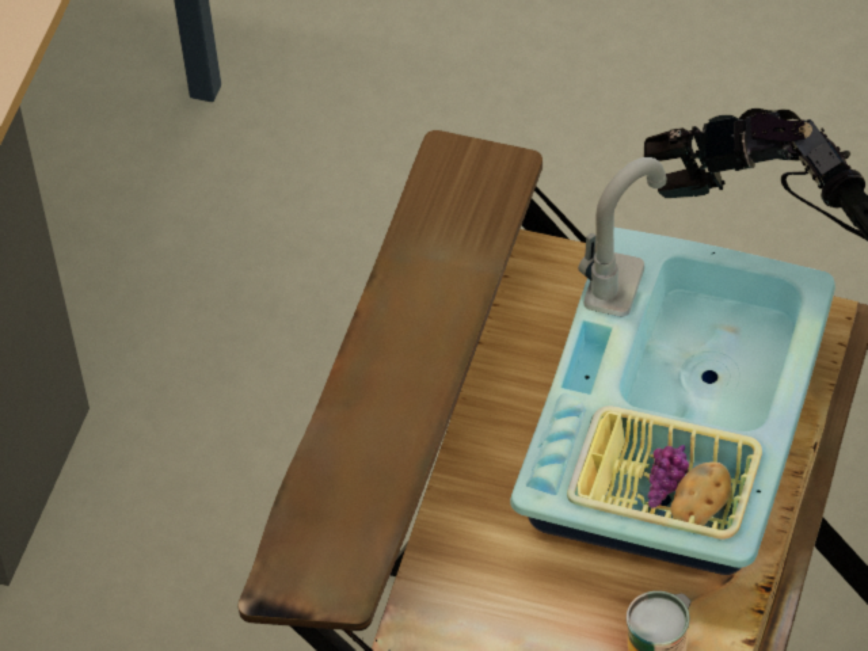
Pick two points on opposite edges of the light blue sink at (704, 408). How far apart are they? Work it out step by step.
Actual span ≈ 26.3 cm
Edges: (558, 364), (794, 435)
Apparent span = √((794 − 558)² + (435 − 364)²) = 246 px
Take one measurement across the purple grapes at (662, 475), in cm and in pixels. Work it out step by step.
Actual span ≈ 3.5 cm
Edges: (649, 474), (683, 478)
Apparent span = √((683 − 649)² + (478 − 474)²) = 34 px
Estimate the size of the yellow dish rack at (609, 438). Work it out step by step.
Actual span ≈ 18.2 cm
Edges: (580, 451), (751, 491)
Apparent span = √((751 − 580)² + (491 − 451)²) = 176 px
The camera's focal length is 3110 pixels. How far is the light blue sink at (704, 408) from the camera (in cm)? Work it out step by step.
Depth = focal length × actual span / apparent span = 3110 × 26.3 / 246 = 332.5 cm
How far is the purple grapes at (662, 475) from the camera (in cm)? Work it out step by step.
Depth = focal length × actual span / apparent span = 3110 × 3.5 / 34 = 320.1 cm
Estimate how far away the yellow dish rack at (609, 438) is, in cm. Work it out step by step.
Depth = focal length × actual span / apparent span = 3110 × 18.2 / 176 = 321.6 cm
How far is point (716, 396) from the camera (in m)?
3.354
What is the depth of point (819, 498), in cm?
331.2
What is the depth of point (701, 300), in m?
3.431
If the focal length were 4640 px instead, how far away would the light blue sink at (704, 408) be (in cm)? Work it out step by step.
Depth = focal length × actual span / apparent span = 4640 × 26.3 / 246 = 496.1 cm
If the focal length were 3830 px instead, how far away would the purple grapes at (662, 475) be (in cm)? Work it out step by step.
Depth = focal length × actual span / apparent span = 3830 × 3.5 / 34 = 394.3 cm
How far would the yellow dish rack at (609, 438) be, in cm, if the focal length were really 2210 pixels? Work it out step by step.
Depth = focal length × actual span / apparent span = 2210 × 18.2 / 176 = 228.5 cm
